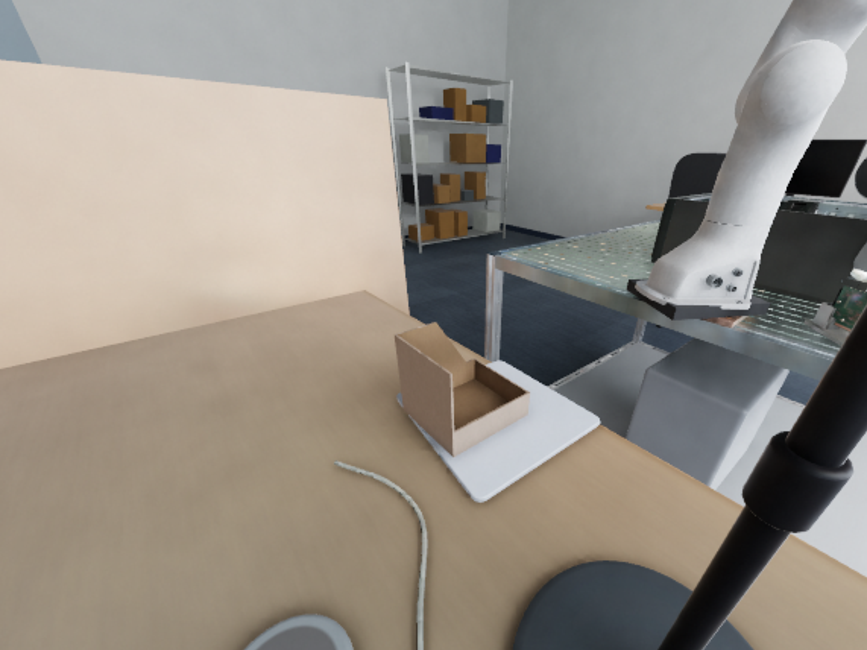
Before the grasp: does the open cardboard box seen at (x=428, y=366) fit within a 4.9 in grip aperture? Answer: no
please estimate depth for the flat white slab seen at (x=533, y=445)
In inches, please. Leave out the unit. Answer: 19.5
